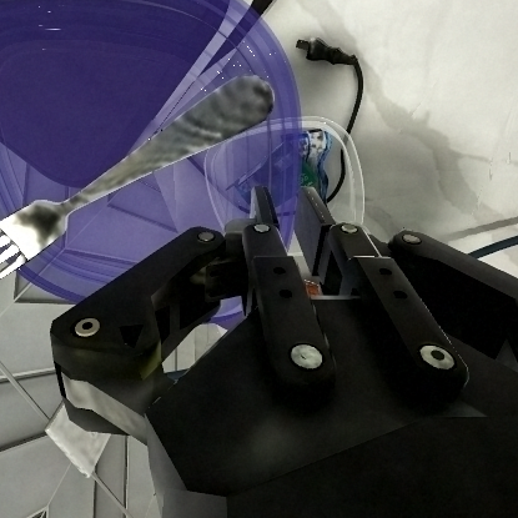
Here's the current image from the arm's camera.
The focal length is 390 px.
> If I want the fingers aimed exactly at the dark blue cable located at [478, 251], how do I shift them without going forward?
[A] 0.235 meters right / 0.136 meters down [B] 0.235 meters left / 0.136 meters down [C] 0.235 meters right / 0.136 meters up [D] 0.235 meters left / 0.136 meters up
[A]
> what's the side-to-side gap from the fingers to the black power cord located at [332, 56]
[A] 0.085 meters right [B] 0.085 meters left
[A]
> What's the along-axis gap between the gripper tips and the black power cord located at [332, 56]?
[A] 0.086 meters [B] 0.145 meters [C] 0.246 meters
[C]
> Looking at the wrist feed, should the fingers be moved up or down to point at the black power cord located at [332, 56]?
[A] down [B] up
[B]
